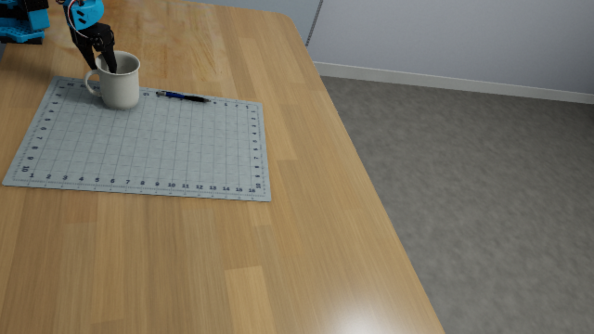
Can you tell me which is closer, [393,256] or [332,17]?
[393,256]

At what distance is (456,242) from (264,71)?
1323 mm

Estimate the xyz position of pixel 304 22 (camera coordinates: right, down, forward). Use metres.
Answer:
(0.045, -0.830, 2.223)

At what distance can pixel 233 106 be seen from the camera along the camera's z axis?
3.030ft

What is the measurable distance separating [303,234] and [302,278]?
0.301ft

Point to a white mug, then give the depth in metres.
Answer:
(118, 96), 0.785 metres

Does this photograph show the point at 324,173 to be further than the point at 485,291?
No

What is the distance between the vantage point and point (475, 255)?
183.3 centimetres

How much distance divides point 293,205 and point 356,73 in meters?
1.973

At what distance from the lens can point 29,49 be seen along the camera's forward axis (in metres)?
0.871

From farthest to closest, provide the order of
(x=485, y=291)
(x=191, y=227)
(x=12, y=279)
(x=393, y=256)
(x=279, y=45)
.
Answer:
1. (x=485, y=291)
2. (x=279, y=45)
3. (x=393, y=256)
4. (x=191, y=227)
5. (x=12, y=279)

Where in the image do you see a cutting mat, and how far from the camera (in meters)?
(197, 152), 0.796 meters

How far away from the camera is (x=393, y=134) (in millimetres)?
2299

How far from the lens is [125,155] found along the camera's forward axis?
2.439 feet

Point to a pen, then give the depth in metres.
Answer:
(197, 98), 0.890 metres

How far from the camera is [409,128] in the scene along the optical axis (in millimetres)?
2390

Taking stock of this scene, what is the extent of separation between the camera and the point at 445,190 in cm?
209.0

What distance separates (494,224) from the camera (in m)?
2.010

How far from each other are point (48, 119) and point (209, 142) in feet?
1.008

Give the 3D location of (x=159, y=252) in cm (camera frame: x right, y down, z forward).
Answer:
(-22.6, 14.1, 63.4)
